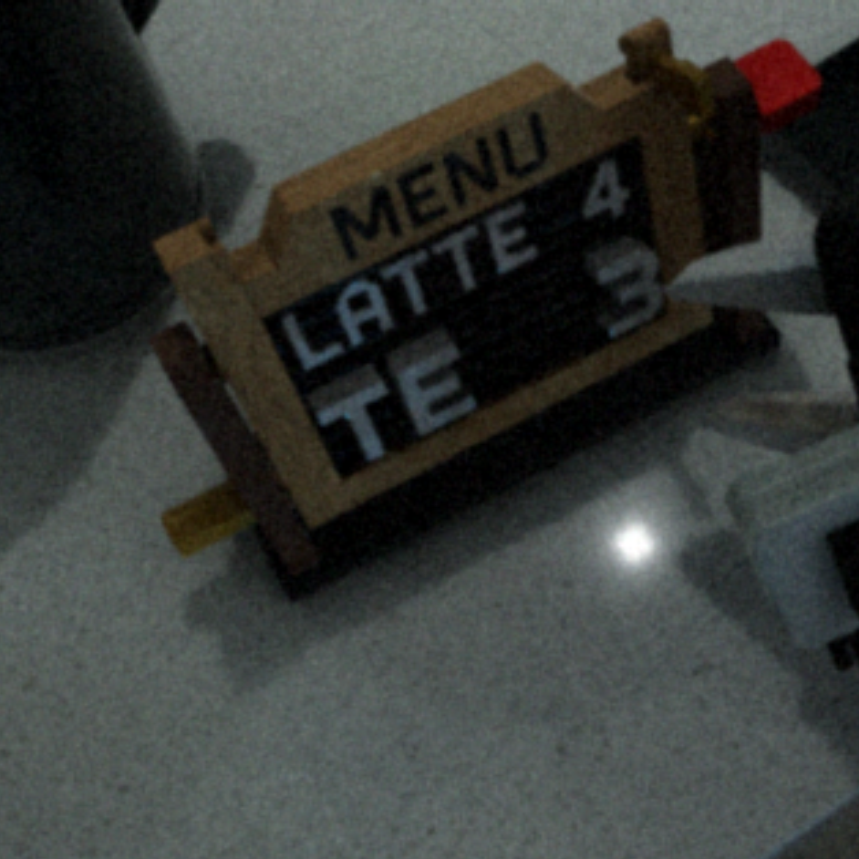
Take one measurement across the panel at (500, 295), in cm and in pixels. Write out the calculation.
Real size ≈ 13.1 cm
Opposite edges: (300, 396), (647, 223)
Size in the image = √((647 - 300)² + (396 - 223)²) = 388 px
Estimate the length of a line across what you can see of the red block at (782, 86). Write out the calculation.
Real size ≈ 2.8 cm
Opposite edges: (762, 46), (797, 117)
Size in the image = √((797 - 762)² + (117 - 46)²) = 79 px
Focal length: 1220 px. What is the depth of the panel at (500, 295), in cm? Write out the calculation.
Depth = focal length × real size / size in the image = 1220 × 13.1 / 388 = 41.2 cm
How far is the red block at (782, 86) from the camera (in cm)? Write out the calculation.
Depth = focal length × real size / size in the image = 1220 × 2.8 / 79 = 43.2 cm
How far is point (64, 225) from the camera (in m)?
0.464
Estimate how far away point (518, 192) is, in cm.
38.1
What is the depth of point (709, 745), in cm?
42.2
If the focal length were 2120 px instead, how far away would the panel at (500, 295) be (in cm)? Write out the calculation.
Depth = focal length × real size / size in the image = 2120 × 13.1 / 388 = 71.6 cm
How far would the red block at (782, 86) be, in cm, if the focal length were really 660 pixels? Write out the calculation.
Depth = focal length × real size / size in the image = 660 × 2.8 / 79 = 23.4 cm
